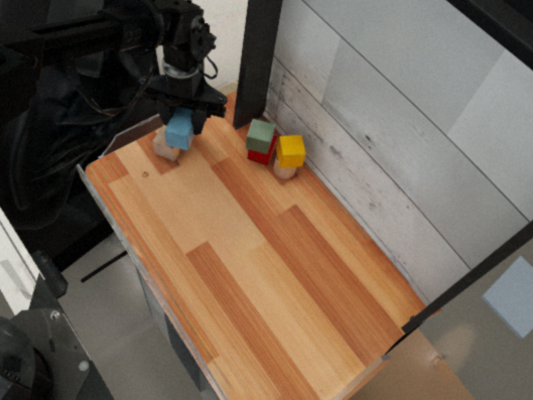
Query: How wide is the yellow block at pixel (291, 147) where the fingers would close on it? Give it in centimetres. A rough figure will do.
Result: 4 centimeters
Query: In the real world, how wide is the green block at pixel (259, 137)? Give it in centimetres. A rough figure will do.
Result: 3 centimeters
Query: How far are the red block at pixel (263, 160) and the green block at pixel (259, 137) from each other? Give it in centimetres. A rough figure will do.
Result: 5 centimeters
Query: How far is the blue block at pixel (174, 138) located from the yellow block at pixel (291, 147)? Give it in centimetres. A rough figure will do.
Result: 14 centimeters
